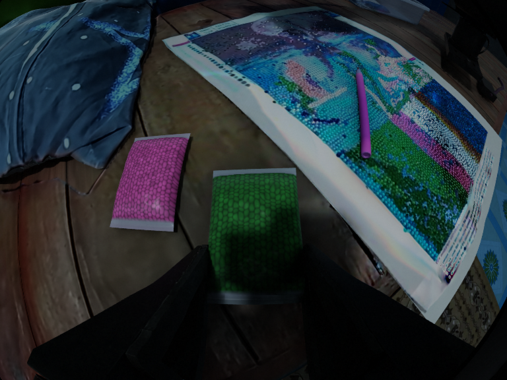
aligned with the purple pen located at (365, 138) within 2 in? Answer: Nope.
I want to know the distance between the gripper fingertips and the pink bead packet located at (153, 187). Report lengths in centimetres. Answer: 6.9 cm.
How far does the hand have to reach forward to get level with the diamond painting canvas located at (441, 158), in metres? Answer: 0.061 m.
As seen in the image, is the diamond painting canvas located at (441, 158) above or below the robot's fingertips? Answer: Above.
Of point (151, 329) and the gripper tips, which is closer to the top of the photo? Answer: The gripper tips.
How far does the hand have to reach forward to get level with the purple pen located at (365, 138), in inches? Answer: 2.5 in.
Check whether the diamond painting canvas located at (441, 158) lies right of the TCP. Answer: Yep.
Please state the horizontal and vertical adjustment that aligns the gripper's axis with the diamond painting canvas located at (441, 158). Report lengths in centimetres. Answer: Right 15.8 cm, up 3.2 cm.
